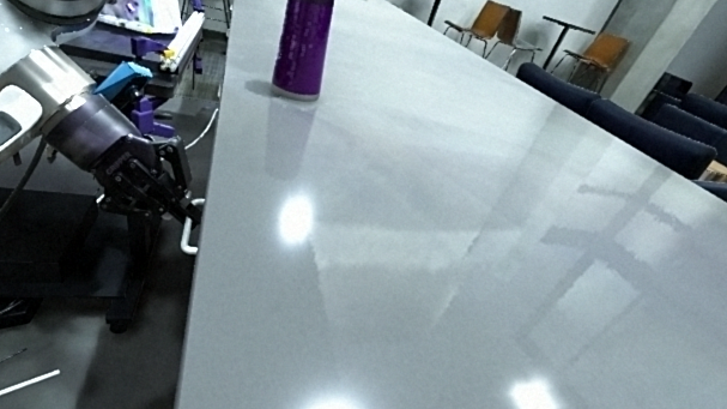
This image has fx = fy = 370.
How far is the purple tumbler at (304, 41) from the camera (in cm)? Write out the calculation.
Real size ≈ 7.2 cm
Opposite edges: (280, 37), (326, 46)
Size in the image = √((326 − 280)² + (46 − 37)²) = 47 px
Distance = focal length × real size ÷ size in the image = 370 × 7.2 ÷ 47 = 56.7 cm
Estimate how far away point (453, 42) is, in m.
1.64
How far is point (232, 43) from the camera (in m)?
0.77
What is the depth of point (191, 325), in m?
0.24
